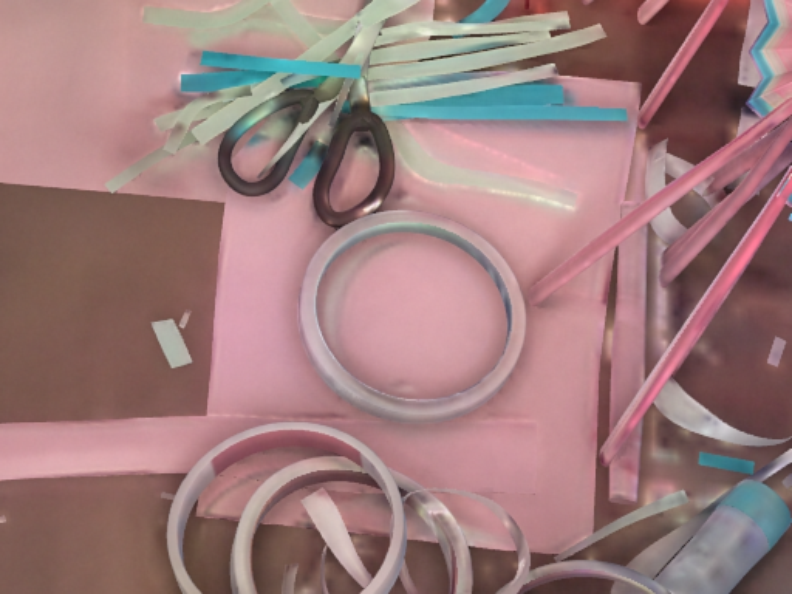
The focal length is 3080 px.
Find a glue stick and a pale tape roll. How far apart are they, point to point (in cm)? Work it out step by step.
Glue stick: pixel (704, 571), depth ≈ 114.4 cm
Pale tape roll: pixel (311, 333), depth ≈ 117.7 cm
Difference across the image ≈ 17.1 cm
Depth difference = 117.7 − 114.4 = 3.3 cm
Straight-line distance = √(difference across the image² + depth difference²) = √(17.1² + 3.3²) = 17.4 cm
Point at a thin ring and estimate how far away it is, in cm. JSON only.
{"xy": [630, 577], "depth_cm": 113.6}
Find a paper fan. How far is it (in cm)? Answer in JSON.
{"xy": [764, 99], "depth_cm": 110.3}
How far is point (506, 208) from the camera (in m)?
1.225
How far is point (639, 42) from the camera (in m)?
1.271
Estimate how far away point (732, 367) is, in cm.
121.1
